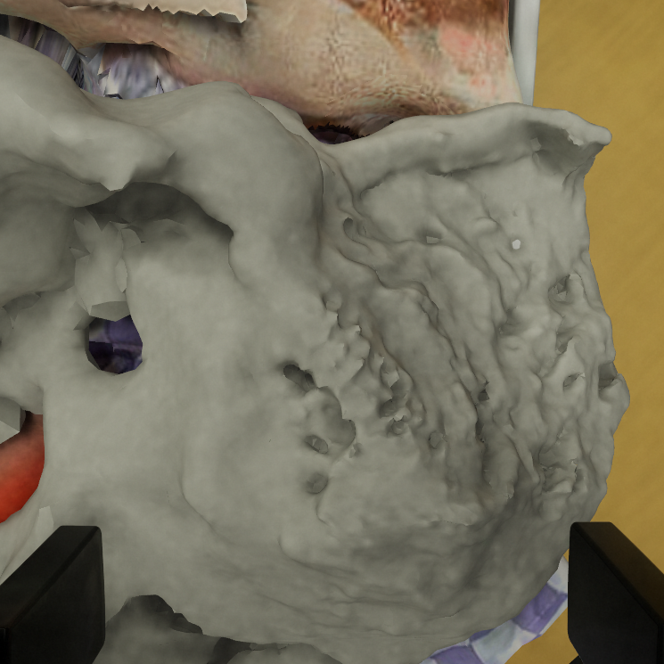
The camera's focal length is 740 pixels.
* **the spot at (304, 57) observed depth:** 17.6 centimeters.
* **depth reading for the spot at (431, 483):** 13.6 centimeters.
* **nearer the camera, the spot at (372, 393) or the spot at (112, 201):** The spot at (372, 393).
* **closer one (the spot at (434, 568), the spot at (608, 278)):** The spot at (434, 568).
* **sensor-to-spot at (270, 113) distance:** 13.6 centimeters.
